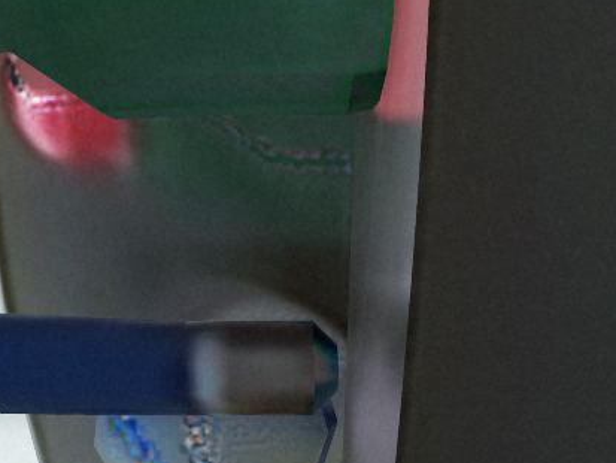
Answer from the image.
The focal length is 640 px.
How far is the point at <254, 88> located from the point at <309, 84>, in mm?
-> 13 mm
I want to know how far the point at <120, 6> is from the point at <15, 30>.
1: 18 mm 2: 36 mm 3: 9 mm
-> 2
Is the point at <309, 84> in excess of 200 mm from the lens?
1: Yes 2: No
-> 2
What's the spatial distance between the point at <309, 2> and the point at <228, 108>?
1: 37 mm 2: 18 mm
-> 1
What's the camera's distance to the point at <15, 30>?
1: 228 mm 2: 143 mm
-> 2
How far away from the viewer does the point at <228, 447> sit?
1: 230 mm 2: 150 mm
-> 1
